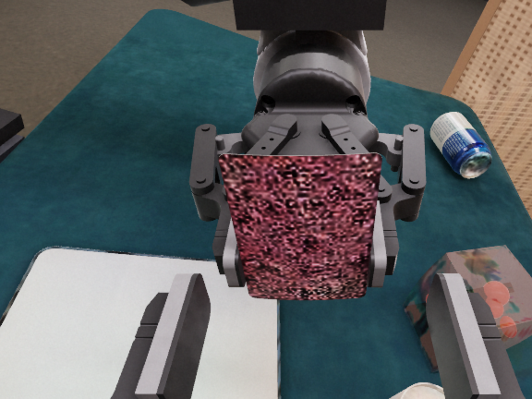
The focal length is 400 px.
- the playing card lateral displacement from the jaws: right: 3 millimetres
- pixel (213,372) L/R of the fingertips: left
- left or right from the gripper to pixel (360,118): right
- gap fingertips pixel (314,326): 290 millimetres
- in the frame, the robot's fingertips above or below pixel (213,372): above
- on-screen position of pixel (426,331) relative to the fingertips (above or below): below
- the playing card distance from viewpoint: 149 millimetres
